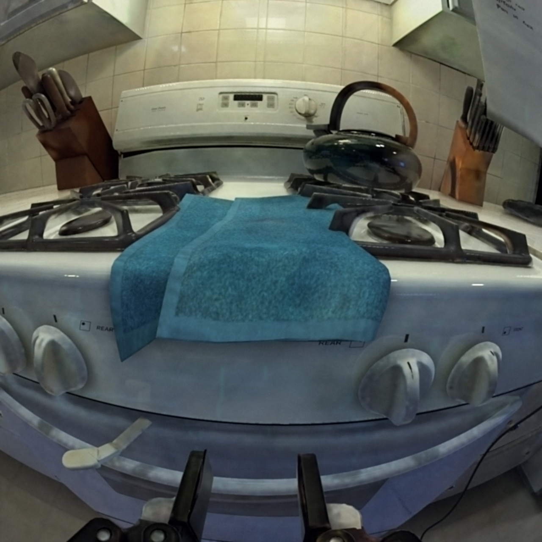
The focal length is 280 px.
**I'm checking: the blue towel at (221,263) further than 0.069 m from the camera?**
Yes.

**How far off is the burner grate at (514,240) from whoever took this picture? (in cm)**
21.9 cm, roughly.

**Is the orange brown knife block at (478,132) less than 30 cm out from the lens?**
No.

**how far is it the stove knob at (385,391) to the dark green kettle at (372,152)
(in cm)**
Roughly 32.6 cm in a straight line.

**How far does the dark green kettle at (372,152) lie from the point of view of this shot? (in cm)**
Depth: 35.4 cm.

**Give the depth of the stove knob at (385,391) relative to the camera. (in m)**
The camera is 0.159 m from the stove knob at (385,391).

